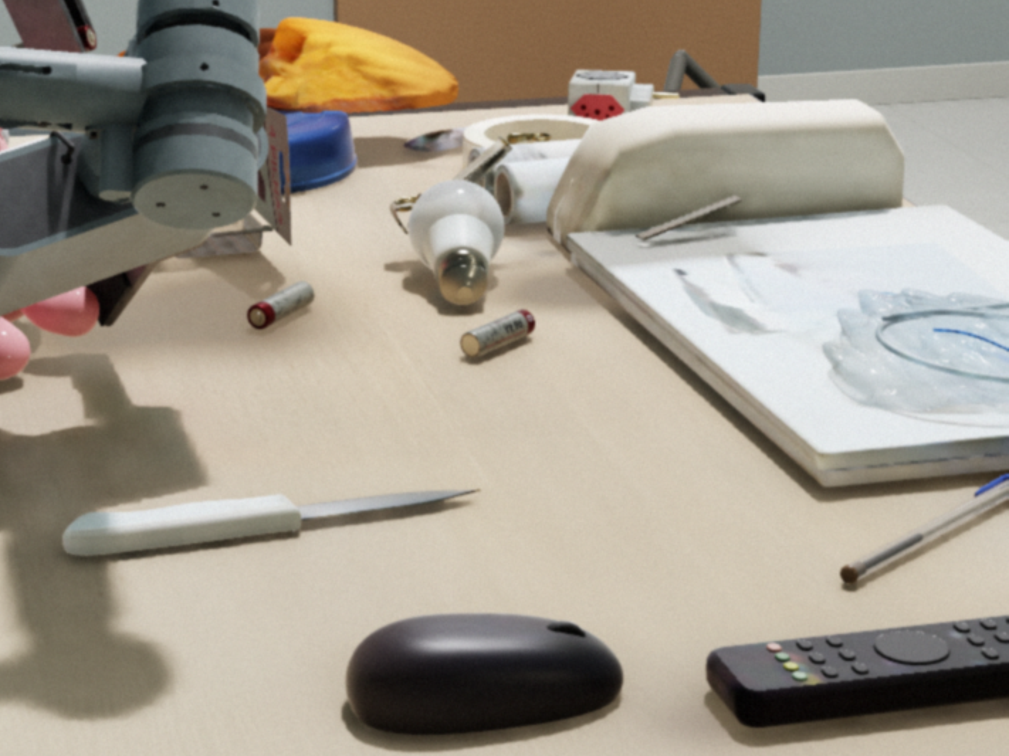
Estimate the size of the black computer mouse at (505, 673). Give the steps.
Real size: about 10.4 cm
Opposite edges: (346, 673), (622, 673)
Size in the image = 622 - 346 = 276 px
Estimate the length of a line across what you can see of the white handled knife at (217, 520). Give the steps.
Real size: about 17.6 cm
Opposite edges: (62, 536), (449, 498)
Size in the image = sqrt((449 - 62)^2 + (536 - 498)^2) = 389 px
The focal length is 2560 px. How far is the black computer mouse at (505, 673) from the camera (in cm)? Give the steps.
Distance from the camera = focal length * real size / size in the image = 2560 * 10.4 / 276 = 96.5 cm
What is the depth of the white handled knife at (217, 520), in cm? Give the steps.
Distance from the camera = focal length * real size / size in the image = 2560 * 17.6 / 389 = 115.8 cm
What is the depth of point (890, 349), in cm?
120.3
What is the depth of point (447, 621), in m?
0.963
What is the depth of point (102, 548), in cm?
110.2
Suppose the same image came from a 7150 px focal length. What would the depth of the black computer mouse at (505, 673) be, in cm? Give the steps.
Distance from the camera = focal length * real size / size in the image = 7150 * 10.4 / 276 = 269.4 cm
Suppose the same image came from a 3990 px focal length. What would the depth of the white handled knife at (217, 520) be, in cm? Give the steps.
Distance from the camera = focal length * real size / size in the image = 3990 * 17.6 / 389 = 180.5 cm
